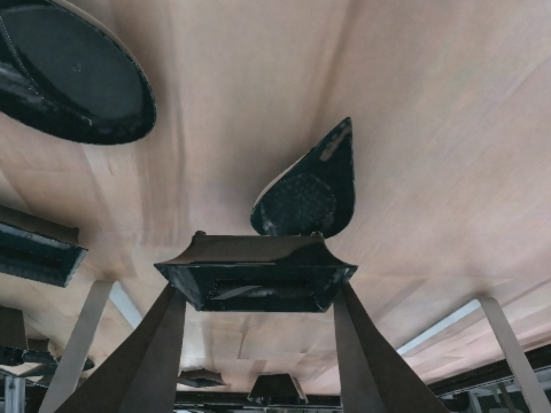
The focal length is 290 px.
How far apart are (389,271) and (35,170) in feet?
0.72

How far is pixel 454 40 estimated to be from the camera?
0.315ft

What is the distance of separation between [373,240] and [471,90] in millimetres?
99

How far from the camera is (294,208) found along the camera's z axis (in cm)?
15.7

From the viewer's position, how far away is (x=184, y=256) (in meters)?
0.09

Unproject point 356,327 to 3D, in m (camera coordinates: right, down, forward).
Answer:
(0.025, 0.038, 0.092)

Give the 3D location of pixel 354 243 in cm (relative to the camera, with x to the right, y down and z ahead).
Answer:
(5.0, 2.4, 18.7)

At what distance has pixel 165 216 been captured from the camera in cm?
16.4

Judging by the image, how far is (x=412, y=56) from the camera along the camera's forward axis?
100 millimetres

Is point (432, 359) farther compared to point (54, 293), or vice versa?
point (432, 359)

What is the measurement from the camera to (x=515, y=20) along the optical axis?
0.09 m

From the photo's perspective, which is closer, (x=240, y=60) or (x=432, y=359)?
(x=240, y=60)

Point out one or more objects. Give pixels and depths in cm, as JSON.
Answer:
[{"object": "black drop-shaped mini plate", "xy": [312, 202], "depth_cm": 15.4}, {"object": "black wavy square bowl", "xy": [2, 330], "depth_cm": 24.4}, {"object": "black square mini plate", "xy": [238, 263], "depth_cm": 8.9}]

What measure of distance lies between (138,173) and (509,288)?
28.2 cm

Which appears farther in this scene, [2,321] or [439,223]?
[2,321]

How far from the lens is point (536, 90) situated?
4.30 inches

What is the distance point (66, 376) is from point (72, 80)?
173mm

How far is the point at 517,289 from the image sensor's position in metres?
0.24
